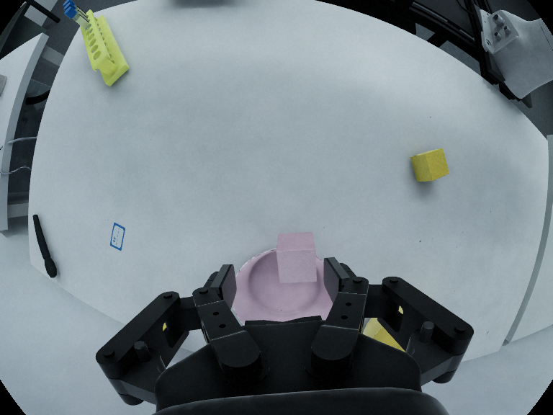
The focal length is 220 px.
In this image, how far are the gripper's fingertips from the test tube rack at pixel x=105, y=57? Roughly is fine.
Answer: 36 cm
how far to pixel x=168, y=155 from gripper tips in each direction
Roughly is fine.
Answer: Left: 14 cm, up: 10 cm, forward: 13 cm
Q: fingertip offset to pixel x=201, y=42 in gripper frame? Roughly is fine.
Answer: Left: 11 cm, up: 27 cm, forward: 14 cm
In the image seen by the wrist camera, must the arm shift upward or downward to aim at pixel x=217, y=16?
Answer: Up
